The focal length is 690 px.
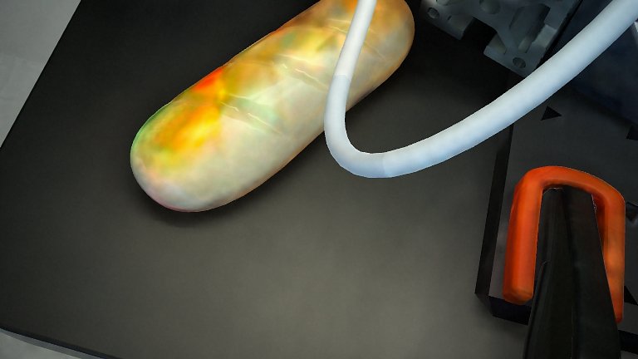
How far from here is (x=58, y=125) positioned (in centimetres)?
20.6

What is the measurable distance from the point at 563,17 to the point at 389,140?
60mm

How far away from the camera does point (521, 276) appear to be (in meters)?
0.171

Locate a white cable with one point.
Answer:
[533,83]

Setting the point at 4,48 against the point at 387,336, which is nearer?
the point at 387,336

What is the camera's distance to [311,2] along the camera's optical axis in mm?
231

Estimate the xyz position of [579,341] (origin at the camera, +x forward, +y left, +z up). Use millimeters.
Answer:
(143, -54, -34)

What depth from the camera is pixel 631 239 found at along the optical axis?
18.8 centimetres

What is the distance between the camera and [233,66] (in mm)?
192

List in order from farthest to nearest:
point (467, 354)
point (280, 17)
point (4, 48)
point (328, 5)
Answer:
1. point (4, 48)
2. point (280, 17)
3. point (328, 5)
4. point (467, 354)

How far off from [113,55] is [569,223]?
0.144 m

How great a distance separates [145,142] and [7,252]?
0.163ft

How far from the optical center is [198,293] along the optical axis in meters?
0.186

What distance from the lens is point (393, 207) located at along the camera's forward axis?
20.0 centimetres

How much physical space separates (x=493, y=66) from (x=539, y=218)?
0.064m

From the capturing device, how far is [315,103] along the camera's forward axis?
0.633 feet

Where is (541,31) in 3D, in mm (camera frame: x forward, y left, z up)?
(197, -63, 42)
